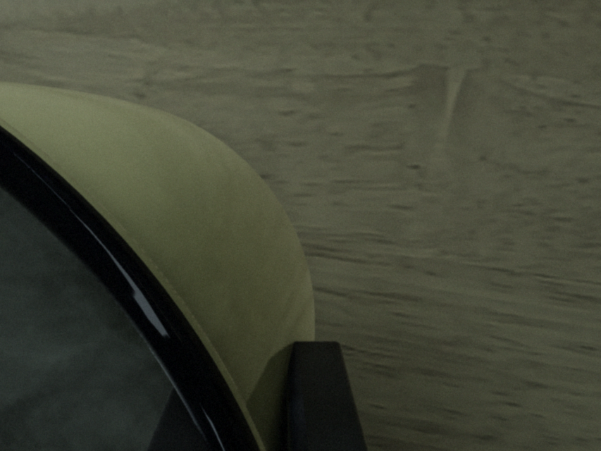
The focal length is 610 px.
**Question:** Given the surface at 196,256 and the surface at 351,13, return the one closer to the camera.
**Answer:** surface at 196,256

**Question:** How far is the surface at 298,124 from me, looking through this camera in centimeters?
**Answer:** 16.6

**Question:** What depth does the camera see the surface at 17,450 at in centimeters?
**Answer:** 12.6

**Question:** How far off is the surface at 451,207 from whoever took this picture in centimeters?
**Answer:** 16.4

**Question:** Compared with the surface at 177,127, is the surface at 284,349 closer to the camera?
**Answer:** Yes

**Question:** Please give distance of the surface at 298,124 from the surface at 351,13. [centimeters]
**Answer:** 3.2

